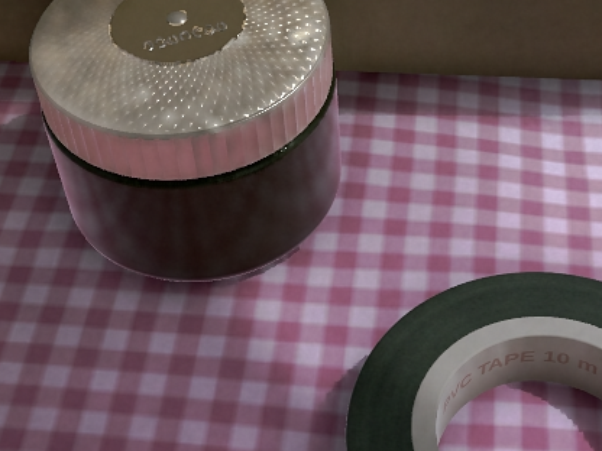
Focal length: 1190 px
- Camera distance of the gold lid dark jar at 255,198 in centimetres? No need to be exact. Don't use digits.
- twenty-one centimetres
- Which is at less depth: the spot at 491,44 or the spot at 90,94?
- the spot at 90,94
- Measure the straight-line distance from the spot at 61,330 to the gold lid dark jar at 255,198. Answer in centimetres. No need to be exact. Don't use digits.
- four centimetres
